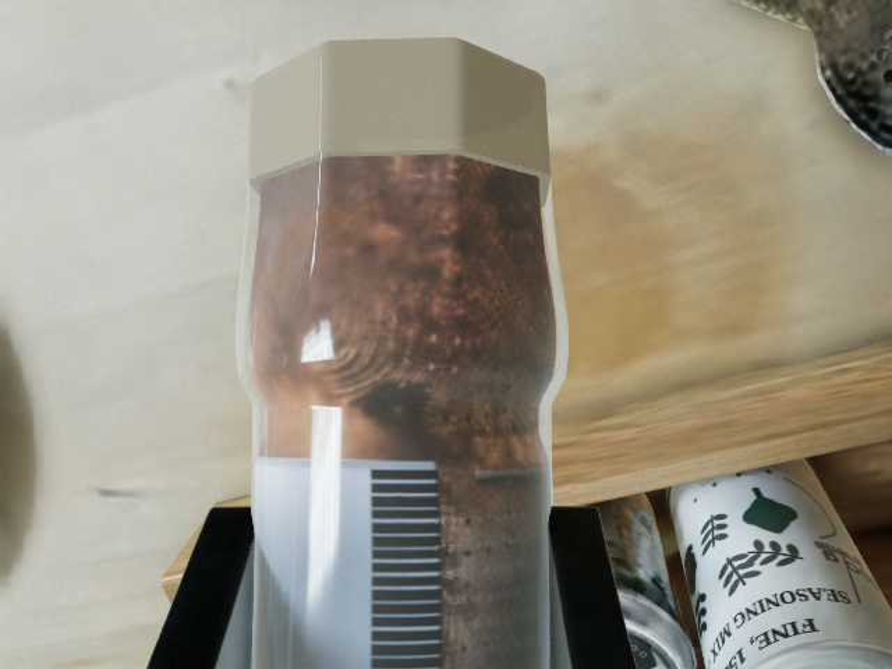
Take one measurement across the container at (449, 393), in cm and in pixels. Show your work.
Actual size ≈ 4.2 cm
Opposite edges: (235, 353), (568, 353)
Size in the image = 568 - 235 = 333 px
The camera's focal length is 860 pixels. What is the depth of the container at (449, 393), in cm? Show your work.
Distance from the camera = focal length × actual size / size in the image = 860 × 4.2 / 333 = 10.8 cm
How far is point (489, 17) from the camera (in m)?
0.268
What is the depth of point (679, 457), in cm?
25.6
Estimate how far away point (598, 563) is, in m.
0.104
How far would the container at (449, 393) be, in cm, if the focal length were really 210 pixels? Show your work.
Distance from the camera = focal length × actual size / size in the image = 210 × 4.2 / 333 = 2.6 cm
